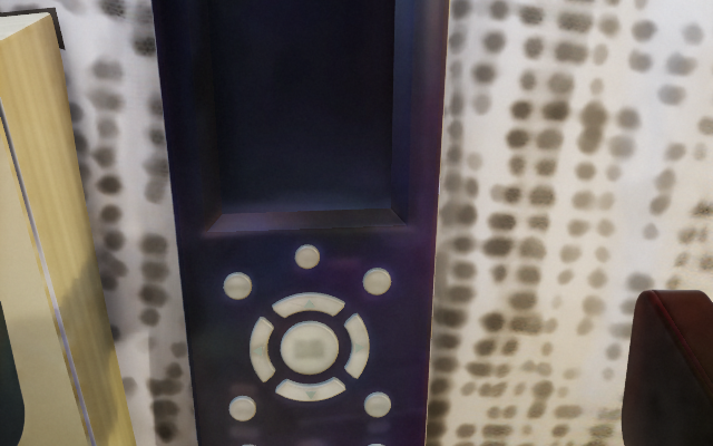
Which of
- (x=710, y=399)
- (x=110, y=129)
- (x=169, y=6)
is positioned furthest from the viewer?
(x=110, y=129)

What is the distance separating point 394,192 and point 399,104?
19 mm

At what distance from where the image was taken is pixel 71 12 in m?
0.182

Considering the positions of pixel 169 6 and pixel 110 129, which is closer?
pixel 169 6

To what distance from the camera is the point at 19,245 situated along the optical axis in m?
0.166

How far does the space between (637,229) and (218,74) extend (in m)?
0.106

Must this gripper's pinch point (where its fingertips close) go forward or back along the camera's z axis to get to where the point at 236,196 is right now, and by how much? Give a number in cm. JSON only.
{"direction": "forward", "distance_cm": 7.4}

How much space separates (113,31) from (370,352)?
9.1 centimetres

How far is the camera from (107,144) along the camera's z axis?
189mm

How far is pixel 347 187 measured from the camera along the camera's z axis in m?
0.182

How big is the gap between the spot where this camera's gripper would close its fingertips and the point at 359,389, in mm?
90

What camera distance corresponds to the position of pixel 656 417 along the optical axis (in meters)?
0.090

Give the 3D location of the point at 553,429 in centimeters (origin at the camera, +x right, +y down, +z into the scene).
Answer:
(5.3, 5.5, 22.4)

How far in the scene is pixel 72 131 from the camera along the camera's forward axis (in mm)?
188

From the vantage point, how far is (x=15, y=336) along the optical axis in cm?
17.5

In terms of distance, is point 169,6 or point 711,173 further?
point 711,173

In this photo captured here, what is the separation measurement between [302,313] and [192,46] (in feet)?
0.205

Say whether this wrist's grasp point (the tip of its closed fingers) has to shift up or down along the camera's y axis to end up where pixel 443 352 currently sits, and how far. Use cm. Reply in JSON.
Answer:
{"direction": "down", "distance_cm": 2.1}

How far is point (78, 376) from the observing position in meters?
0.183

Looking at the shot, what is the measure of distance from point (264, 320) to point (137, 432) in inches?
2.18

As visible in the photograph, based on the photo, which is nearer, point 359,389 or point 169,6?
point 169,6

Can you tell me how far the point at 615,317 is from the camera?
0.211 meters

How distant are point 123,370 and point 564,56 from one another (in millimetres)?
130

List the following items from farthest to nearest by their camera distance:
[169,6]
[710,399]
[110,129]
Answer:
[110,129], [169,6], [710,399]

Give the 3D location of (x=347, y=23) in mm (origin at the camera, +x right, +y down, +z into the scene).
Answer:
(-2, -41, 171)

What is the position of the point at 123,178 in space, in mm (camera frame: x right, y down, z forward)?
(-53, -10, 191)

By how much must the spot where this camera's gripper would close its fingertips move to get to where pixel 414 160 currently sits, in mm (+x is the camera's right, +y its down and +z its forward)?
(17, -25, 70)
